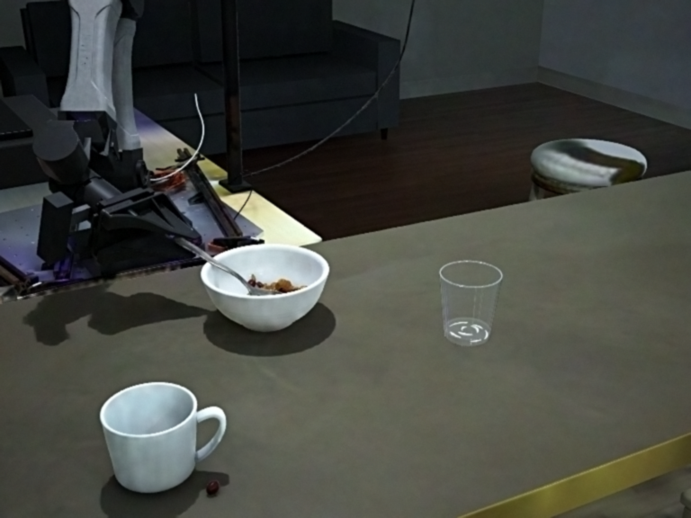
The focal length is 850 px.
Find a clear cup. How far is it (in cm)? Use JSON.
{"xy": [475, 309], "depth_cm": 102.2}
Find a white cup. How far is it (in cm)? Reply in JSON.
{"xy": [166, 440], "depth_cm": 77.1}
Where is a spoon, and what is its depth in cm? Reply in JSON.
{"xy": [258, 290], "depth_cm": 110.6}
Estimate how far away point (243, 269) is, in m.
1.158
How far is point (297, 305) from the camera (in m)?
1.044
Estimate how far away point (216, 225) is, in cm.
157.0
